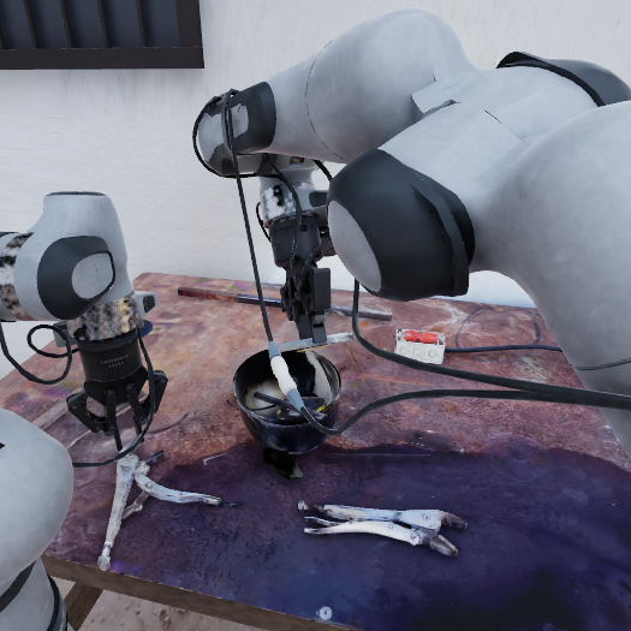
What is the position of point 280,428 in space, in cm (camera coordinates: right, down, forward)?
(-5.4, 17.3, 75.2)

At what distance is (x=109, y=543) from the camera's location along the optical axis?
660mm

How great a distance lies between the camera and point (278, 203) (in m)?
0.703

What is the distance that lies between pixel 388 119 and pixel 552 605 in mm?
606

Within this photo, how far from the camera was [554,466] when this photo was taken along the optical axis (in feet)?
2.636

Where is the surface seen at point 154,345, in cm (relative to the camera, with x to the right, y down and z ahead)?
(-37.6, 7.0, 112.9)

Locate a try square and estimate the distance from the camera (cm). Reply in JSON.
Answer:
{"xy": [307, 343], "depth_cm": 69.8}

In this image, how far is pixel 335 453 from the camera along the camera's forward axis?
0.827 metres

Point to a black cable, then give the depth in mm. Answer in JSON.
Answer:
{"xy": [466, 350], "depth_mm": 1075}

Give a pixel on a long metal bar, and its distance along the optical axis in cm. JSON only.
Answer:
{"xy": [246, 298], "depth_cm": 130.7}

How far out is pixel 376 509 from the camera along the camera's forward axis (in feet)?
2.389

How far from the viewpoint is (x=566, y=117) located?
0.961ft

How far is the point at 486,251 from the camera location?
0.278m

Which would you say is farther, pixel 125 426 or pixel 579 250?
pixel 125 426

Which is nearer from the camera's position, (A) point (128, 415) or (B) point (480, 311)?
(A) point (128, 415)

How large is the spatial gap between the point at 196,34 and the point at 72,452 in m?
1.013

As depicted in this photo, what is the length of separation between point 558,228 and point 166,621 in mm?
1584

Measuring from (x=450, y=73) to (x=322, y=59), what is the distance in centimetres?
10.8

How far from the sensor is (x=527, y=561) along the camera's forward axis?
25.81 inches

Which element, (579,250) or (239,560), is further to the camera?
(239,560)

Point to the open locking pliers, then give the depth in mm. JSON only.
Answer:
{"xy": [125, 470], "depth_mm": 771}
